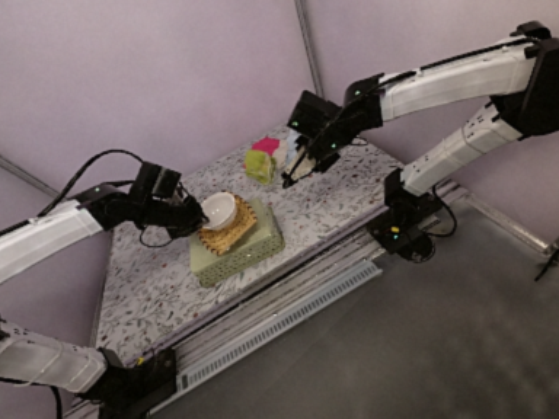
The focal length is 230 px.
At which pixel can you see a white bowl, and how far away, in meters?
[219,202], 0.682 meters

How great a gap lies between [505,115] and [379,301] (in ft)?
1.362

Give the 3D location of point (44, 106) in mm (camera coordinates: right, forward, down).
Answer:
(-793, 830, -349)

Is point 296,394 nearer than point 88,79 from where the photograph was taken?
Yes

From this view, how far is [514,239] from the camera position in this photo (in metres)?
0.484

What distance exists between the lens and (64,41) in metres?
0.750

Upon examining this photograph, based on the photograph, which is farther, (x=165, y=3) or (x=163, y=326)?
(x=165, y=3)

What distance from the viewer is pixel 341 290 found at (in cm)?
55.8

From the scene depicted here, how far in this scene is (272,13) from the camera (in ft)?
2.884

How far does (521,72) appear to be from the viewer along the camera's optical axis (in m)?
0.270

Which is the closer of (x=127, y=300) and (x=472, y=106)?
(x=472, y=106)

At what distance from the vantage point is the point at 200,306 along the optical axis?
0.679 m

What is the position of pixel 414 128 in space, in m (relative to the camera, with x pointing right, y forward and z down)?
(0.414, 0.670, -0.246)

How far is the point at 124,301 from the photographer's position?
2.605ft

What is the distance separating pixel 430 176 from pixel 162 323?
797 mm

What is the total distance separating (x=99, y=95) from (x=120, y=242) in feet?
1.869

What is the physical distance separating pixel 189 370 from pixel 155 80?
0.964 m

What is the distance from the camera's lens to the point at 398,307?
1.609 feet
